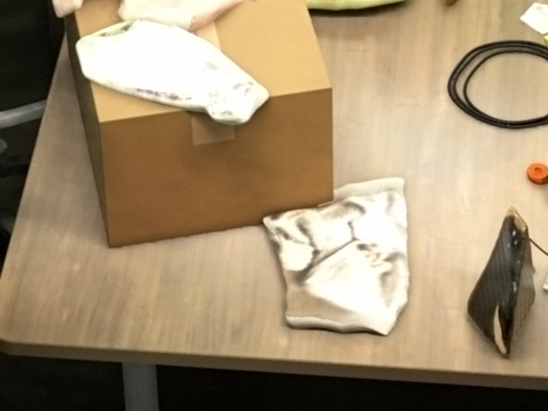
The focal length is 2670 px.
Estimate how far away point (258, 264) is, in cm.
404.0
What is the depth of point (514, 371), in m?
3.88
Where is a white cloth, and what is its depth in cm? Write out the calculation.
Location: (342, 242)
Edges: (281, 265), (407, 254)
Span in the image = √((407 - 281)² + (265 - 254)²) = 126 px
True span ≈ 19.3 cm
Depth = focal length · true span / span in the image = 2670 · 19.3 / 126 = 409.0 cm
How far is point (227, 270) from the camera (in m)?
4.03
